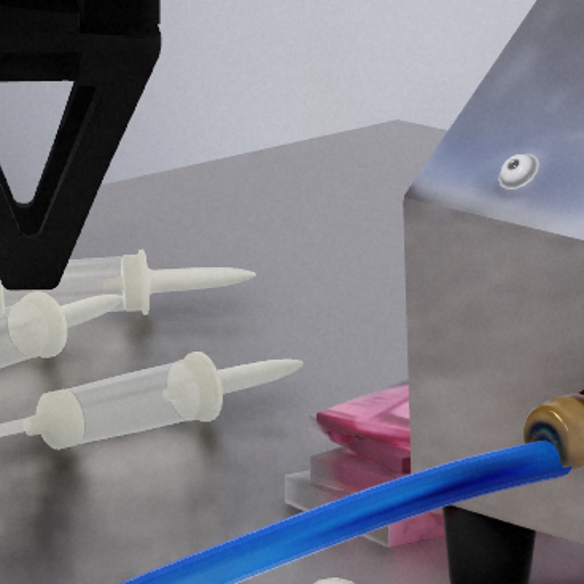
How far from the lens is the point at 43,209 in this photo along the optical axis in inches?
50.31

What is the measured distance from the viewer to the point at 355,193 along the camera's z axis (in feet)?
4.635

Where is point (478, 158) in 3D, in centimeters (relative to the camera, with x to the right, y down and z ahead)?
(4.0, -2.9, 101.9)

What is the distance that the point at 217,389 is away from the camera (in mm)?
1161

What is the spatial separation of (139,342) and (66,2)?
3.68 inches

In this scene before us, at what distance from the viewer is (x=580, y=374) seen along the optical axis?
99.5cm

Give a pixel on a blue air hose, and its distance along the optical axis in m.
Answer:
(228,562), 0.893 m

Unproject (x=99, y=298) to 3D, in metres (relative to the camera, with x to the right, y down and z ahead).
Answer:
(-0.051, 0.002, 1.240)

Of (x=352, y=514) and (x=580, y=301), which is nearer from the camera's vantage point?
(x=352, y=514)

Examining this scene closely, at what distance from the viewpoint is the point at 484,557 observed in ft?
3.393

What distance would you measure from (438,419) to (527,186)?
0.060m

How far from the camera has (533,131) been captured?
101.5 cm

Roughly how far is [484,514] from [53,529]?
0.113m

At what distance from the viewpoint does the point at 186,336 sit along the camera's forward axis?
49.26 inches

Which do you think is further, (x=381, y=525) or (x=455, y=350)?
(x=455, y=350)

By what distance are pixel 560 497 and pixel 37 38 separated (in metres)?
0.262

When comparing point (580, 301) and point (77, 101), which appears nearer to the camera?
point (580, 301)

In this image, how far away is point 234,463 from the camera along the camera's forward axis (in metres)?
1.136
